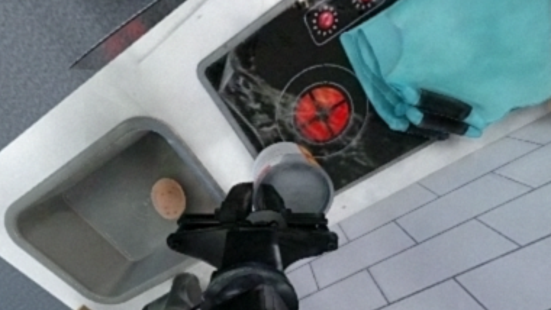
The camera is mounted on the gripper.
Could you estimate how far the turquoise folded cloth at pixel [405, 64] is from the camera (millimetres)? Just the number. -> 222
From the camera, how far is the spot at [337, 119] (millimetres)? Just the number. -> 245
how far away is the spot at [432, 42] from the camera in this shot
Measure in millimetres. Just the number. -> 220
